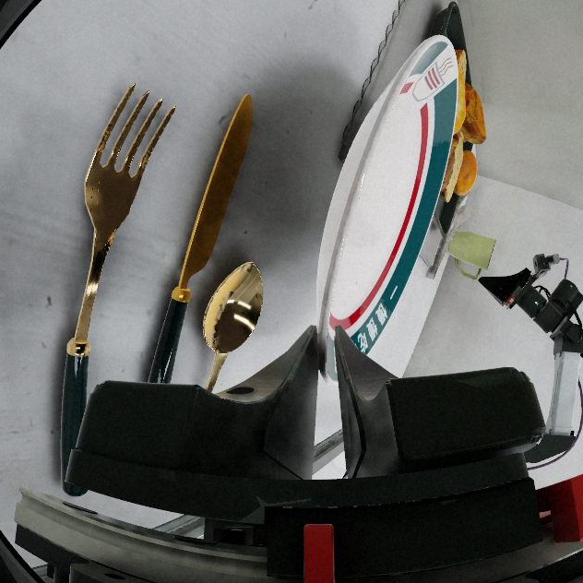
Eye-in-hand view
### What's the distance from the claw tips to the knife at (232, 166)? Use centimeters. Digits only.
8.9

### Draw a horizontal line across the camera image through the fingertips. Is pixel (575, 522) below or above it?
below

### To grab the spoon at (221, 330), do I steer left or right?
left

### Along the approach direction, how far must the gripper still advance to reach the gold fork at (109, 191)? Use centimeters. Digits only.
1.5

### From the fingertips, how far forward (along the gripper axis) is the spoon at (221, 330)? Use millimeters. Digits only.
21

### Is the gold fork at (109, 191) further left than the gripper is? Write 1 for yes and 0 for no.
1

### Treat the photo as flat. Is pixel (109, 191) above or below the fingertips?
above

